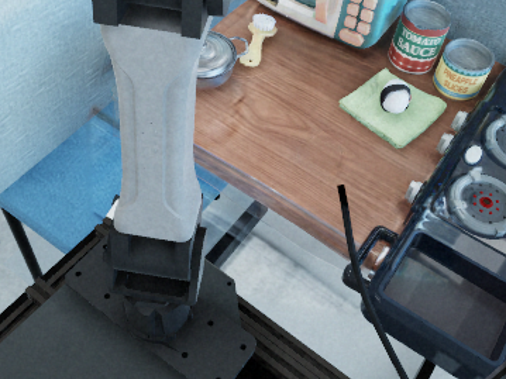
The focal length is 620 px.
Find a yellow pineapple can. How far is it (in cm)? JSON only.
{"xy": [448, 78], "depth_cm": 84.5}
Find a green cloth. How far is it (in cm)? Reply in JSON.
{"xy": [364, 106], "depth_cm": 83.6}
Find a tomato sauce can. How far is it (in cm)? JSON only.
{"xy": [424, 31], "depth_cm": 83.1}
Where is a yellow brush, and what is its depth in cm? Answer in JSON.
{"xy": [262, 23], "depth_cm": 89.5}
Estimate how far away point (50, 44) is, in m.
0.902
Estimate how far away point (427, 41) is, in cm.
84.3
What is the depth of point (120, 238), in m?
0.506
